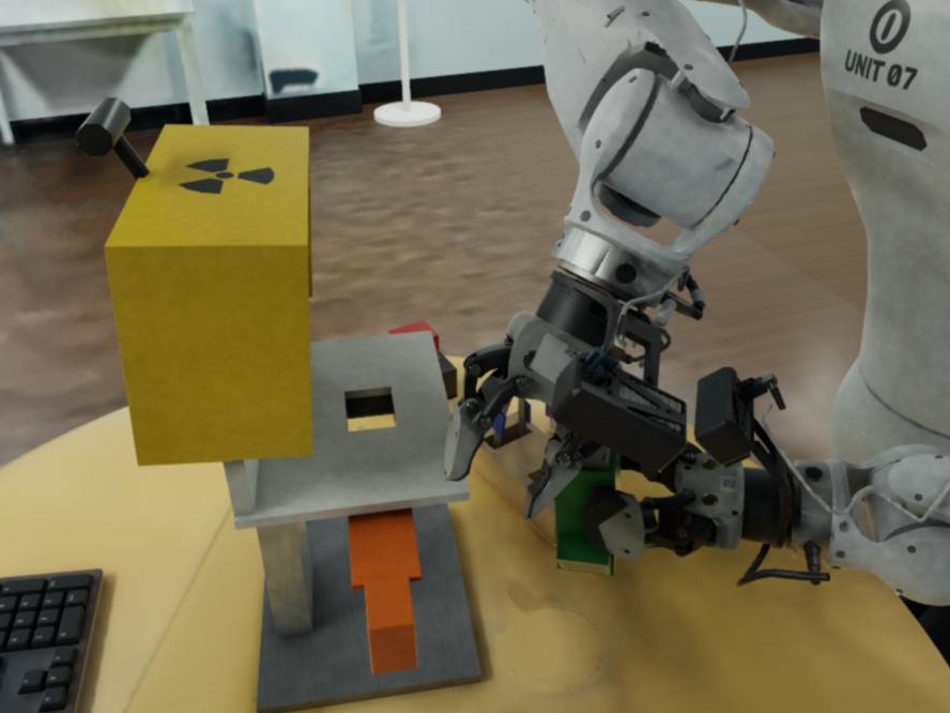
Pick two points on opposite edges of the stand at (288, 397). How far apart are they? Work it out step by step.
Real span ≈ 46.2 cm
Edge pixels: (237, 125), (346, 703)
Span in the image = √((346 − 237)² + (703 − 125)²) = 588 px
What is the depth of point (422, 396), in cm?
66.1
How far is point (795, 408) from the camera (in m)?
2.186
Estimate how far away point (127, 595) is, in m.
0.761
